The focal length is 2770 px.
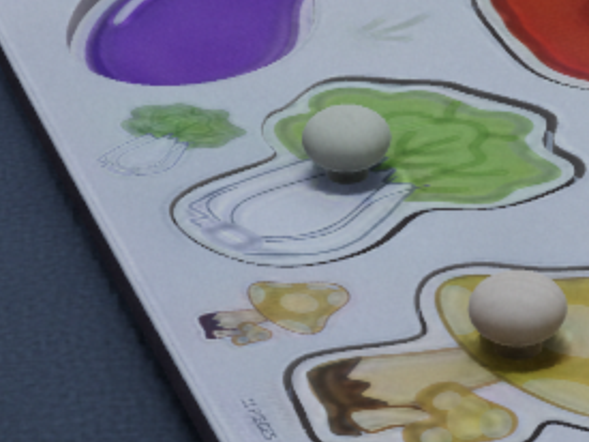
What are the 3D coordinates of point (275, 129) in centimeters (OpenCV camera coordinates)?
(-0.3, -1.5, 45.0)

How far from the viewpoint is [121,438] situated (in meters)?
0.383

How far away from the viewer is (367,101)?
1.501 feet

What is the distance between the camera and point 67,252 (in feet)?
1.413

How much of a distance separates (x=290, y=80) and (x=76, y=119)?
0.037 m

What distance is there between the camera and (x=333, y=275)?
0.404 metres

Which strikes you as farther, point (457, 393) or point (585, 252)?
point (585, 252)

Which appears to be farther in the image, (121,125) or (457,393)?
(121,125)

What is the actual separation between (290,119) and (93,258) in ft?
0.147

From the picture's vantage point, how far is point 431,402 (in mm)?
370

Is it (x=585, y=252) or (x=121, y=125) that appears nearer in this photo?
(x=585, y=252)

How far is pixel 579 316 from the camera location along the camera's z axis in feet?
1.279

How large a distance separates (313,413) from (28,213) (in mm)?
90

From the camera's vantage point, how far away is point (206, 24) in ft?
1.626

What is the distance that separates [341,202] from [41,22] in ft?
0.293

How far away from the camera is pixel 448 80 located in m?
0.463

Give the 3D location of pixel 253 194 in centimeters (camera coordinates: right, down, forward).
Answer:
(-0.6, -0.4, 42.9)

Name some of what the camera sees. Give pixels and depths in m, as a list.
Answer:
- white vegetable puzzle board (138,24): 0.497 m
